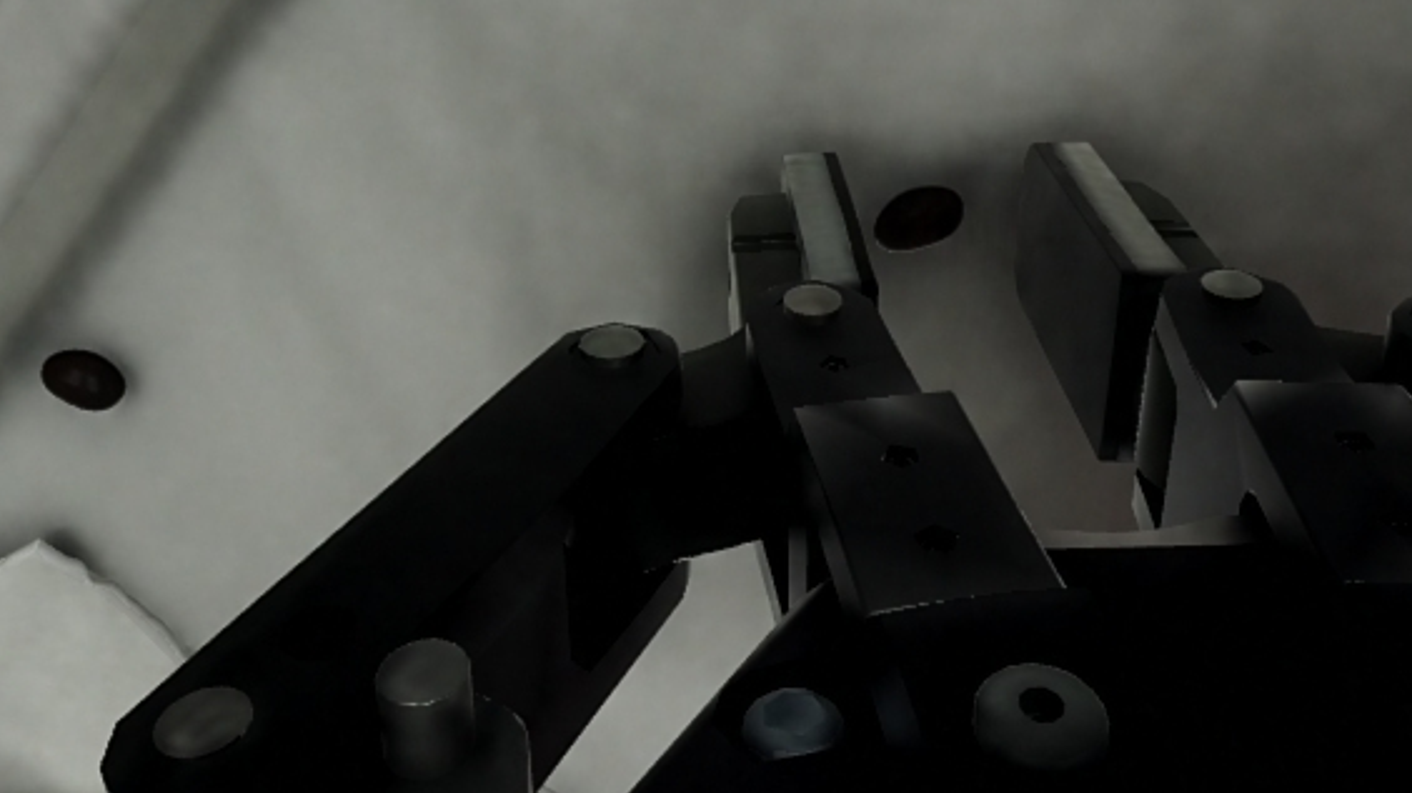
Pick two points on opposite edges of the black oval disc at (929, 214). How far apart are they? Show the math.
True span: about 1.2 cm
Edge pixels: (873, 229), (963, 206)
Span in pixels = sqrt((963 - 873)^2 + (229 - 206)^2) = 93 px
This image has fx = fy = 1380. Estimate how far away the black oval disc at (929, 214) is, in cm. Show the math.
Depth = focal length * true span / span in pixels = 1380 * 1.2 / 93 = 17.8 cm
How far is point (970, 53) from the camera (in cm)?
16.9
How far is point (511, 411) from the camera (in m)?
0.112
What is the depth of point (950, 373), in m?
0.188
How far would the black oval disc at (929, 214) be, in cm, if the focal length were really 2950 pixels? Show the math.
Depth = focal length * true span / span in pixels = 2950 * 1.2 / 93 = 38.1 cm
